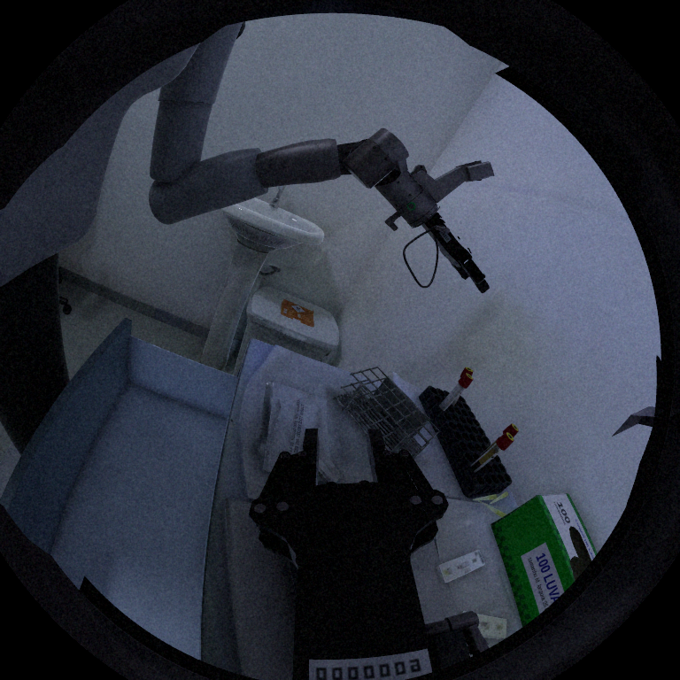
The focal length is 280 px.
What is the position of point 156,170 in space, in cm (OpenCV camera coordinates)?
(-27.0, -24.9, 28.8)

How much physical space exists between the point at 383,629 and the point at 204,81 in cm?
50.5

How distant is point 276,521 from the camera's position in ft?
0.319

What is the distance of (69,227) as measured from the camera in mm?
137

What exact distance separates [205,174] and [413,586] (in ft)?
1.488

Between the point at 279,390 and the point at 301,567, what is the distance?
0.204 meters

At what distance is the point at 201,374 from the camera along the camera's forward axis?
1.031 ft

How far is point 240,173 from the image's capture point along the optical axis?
1.037 ft

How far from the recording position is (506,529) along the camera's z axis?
0.728ft

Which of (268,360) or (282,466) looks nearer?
(282,466)

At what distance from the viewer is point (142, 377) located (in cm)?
30.7

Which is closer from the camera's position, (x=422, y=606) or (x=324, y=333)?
(x=422, y=606)

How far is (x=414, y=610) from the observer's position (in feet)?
0.189

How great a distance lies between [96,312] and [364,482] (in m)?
1.649

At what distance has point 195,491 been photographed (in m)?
0.250

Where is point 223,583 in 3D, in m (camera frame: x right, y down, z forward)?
(-0.071, 0.148, 0.110)

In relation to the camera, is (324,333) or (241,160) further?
(324,333)
